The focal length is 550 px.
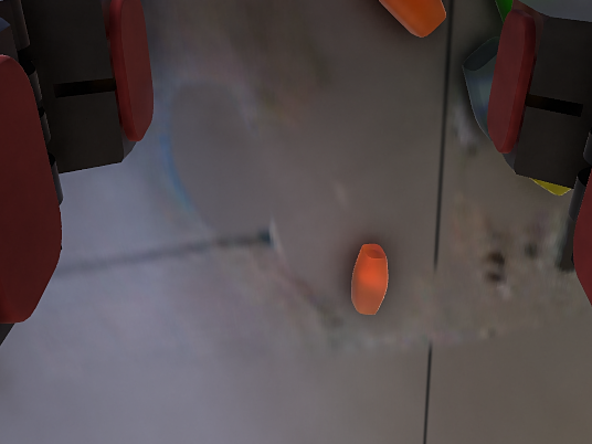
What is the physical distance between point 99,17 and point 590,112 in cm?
11.0

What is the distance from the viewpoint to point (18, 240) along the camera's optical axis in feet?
0.26

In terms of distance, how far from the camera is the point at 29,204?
0.08 metres

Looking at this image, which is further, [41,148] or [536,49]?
[536,49]

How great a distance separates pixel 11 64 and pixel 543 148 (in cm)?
11.1

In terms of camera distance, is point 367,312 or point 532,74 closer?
point 532,74

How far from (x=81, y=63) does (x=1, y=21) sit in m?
0.04

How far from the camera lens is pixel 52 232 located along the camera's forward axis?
93mm

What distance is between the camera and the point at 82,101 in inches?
5.06

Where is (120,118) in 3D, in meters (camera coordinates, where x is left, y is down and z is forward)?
(0.041, -0.025, 0.136)

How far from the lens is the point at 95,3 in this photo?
4.79 inches

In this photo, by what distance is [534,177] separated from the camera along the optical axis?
13.4 centimetres

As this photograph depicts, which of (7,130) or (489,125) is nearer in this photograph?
(7,130)

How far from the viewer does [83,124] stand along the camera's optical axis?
0.429 ft

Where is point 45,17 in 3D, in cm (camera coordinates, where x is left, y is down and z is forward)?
(5.1, -4.2, 11.8)

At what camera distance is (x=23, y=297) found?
0.08 m

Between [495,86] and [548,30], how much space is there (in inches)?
1.30
